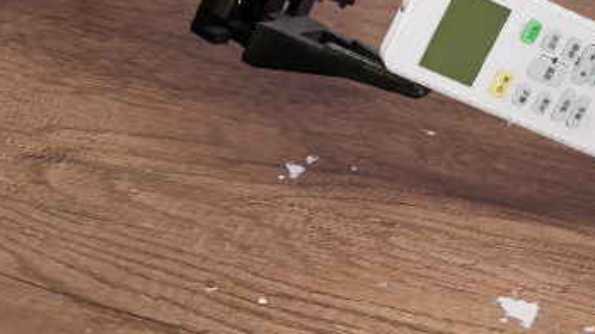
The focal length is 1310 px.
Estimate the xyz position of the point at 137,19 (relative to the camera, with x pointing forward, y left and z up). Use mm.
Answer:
(879, 108, 99)

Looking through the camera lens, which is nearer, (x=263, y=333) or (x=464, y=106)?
(x=263, y=333)

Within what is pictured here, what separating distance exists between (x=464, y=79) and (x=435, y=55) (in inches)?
0.69

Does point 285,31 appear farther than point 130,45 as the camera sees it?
No

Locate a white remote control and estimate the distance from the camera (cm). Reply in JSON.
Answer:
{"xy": [491, 41], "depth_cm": 55.9}

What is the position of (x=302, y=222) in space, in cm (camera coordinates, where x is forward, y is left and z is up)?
(67.9, -0.3, -2.9)

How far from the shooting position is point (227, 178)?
28.13 inches

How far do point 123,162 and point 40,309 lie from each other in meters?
0.131

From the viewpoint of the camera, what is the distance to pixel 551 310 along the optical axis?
2.029 feet

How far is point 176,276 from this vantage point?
2.100 feet

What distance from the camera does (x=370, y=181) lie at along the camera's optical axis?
71.2 centimetres

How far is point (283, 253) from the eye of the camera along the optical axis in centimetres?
65.7

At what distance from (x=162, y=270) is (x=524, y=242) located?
18.3 cm

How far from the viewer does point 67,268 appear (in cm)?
64.6

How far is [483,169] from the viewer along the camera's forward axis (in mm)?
722

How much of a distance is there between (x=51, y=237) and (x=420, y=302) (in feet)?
0.626

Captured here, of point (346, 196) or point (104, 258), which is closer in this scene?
point (104, 258)

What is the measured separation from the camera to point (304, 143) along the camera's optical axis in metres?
0.745
